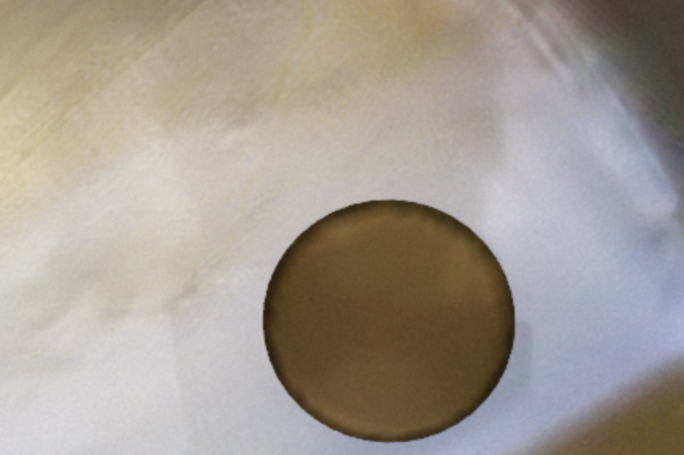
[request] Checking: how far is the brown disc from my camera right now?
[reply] It's 7.9in away.
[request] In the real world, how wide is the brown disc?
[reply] 3.2in wide.
